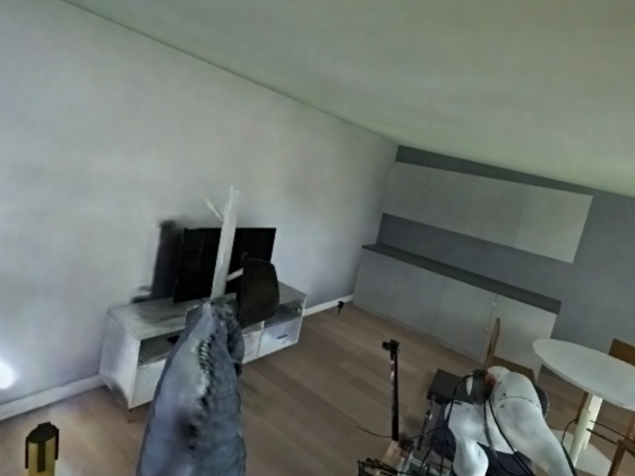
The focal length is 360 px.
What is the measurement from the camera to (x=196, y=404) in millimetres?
1010

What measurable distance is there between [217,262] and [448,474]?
3.860 ft

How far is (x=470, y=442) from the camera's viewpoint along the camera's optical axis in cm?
129.8

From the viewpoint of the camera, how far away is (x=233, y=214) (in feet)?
3.62

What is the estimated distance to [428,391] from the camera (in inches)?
82.84

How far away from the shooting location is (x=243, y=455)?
122.4 cm

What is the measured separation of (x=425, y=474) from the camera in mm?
1560

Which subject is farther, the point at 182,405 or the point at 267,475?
the point at 267,475

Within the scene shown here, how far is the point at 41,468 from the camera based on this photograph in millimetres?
1099

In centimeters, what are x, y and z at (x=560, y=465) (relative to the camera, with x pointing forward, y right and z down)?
(80.5, 53.9, 50.6)

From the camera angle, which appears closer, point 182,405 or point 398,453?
point 182,405

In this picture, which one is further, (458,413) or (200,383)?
(458,413)

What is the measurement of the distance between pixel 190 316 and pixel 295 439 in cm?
180.2

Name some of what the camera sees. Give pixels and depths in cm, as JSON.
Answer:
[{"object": "blue-grey coat", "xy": [190, 415], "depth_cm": 100.8}, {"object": "barrier post", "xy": [42, 475], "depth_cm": 111.3}, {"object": "white coat stand", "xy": [229, 224], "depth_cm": 110.9}]

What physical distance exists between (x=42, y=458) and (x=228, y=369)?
594mm

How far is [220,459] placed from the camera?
1.02 meters

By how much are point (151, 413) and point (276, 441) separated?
5.595 ft

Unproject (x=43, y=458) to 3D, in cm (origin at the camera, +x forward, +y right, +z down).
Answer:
(109.5, -78.1, 63.4)
